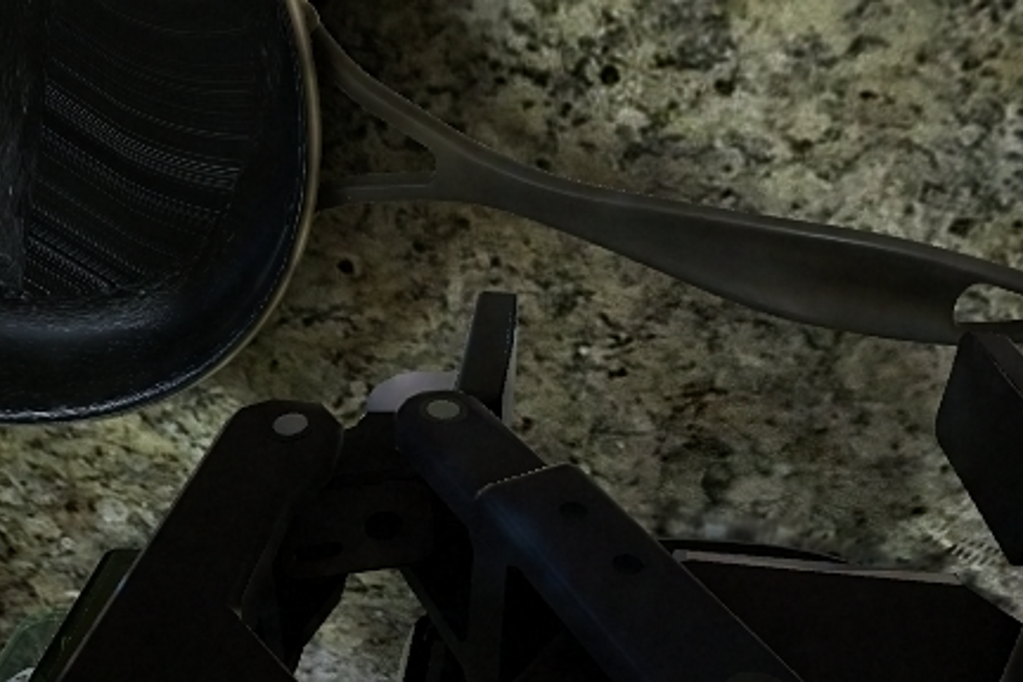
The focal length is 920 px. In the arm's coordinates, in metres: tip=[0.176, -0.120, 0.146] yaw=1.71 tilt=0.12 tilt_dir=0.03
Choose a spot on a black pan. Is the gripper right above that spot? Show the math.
Black pan: at (129, 264)
Where the gripper would land: (682, 65)
Offset right in the picture ~ -0.195 m
Offset up in the picture ~ -0.089 m
Picture right, in the arm's axes = (cos(yaw), sin(yaw)) = (cos(1.71), sin(1.71)) = (-0.139, 0.990)
Picture up, in the arm's axes = (-sin(yaw), cos(yaw)) = (-0.990, -0.139)
Move = offset right * picture right + offset up * picture up = -0.195 * (-0.139, 0.990) + (-0.089) * (-0.990, -0.139) = (0.115, -0.181) m
Goal = tip + move = (0.176, -0.120) + (0.115, -0.181) = (0.291, -0.301) m
Length of the move = sqrt(0.115**2 + (-0.181)**2) = 0.214 m
Lined up (within 0.02 m)? 0.214 >= 0.02, so no
